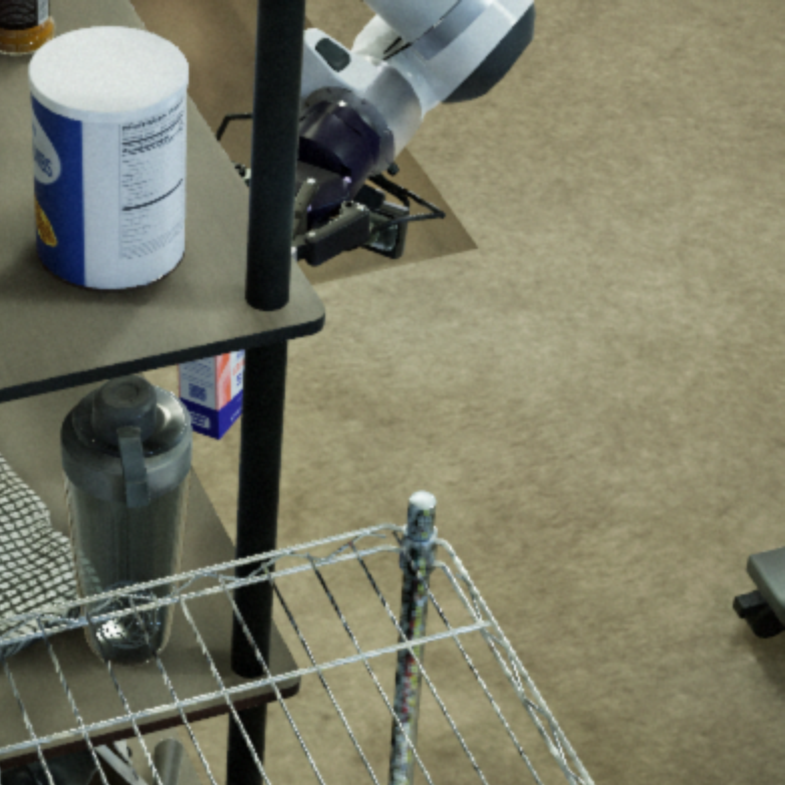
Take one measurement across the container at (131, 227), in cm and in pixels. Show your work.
Real span ≈ 9.9 cm
Opposite edges: (34, 191), (184, 191)
Span in pixels = 184 − 34 = 150 px
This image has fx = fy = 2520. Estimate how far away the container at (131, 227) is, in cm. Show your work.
Distance = focal length × real span ÷ span in pixels = 2520 × 9.9 ÷ 150 = 166.3 cm
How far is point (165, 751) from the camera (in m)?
2.263
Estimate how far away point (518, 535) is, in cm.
306.2
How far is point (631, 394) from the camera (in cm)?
324.9
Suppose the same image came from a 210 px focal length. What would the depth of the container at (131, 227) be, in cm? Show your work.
Distance = focal length × real span ÷ span in pixels = 210 × 9.9 ÷ 150 = 13.9 cm
